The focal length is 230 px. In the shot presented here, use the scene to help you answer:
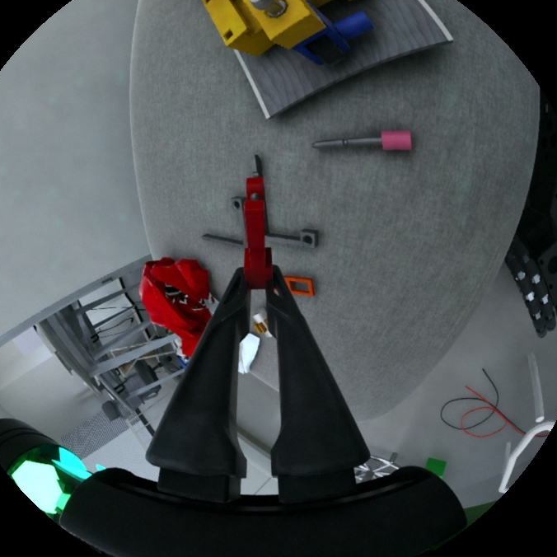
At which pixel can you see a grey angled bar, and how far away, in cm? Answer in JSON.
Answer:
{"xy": [305, 233], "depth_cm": 15.0}

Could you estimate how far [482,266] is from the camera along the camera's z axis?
114 millimetres

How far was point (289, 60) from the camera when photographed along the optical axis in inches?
3.31

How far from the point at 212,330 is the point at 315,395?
3.4 cm

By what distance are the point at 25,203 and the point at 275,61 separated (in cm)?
59.0

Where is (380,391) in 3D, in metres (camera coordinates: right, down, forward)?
(0.113, 0.125, 0.212)

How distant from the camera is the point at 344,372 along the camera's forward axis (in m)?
0.214

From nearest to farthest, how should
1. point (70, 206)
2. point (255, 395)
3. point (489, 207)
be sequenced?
point (489, 207)
point (70, 206)
point (255, 395)

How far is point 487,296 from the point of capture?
362 millimetres

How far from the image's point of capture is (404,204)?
114mm

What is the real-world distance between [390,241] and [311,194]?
0.059 metres

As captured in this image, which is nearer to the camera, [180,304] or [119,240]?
[180,304]

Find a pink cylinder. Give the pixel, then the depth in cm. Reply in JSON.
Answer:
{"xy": [400, 138], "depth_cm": 8.8}

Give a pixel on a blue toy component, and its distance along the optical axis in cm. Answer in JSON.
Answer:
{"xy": [344, 26], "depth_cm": 5.0}

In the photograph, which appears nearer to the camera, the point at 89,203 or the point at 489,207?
the point at 489,207

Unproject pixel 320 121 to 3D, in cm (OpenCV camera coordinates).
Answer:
(2.6, -9.2, 11.1)

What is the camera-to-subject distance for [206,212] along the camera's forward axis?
204 millimetres

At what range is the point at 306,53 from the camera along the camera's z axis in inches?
2.46

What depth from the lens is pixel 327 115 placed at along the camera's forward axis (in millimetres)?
107
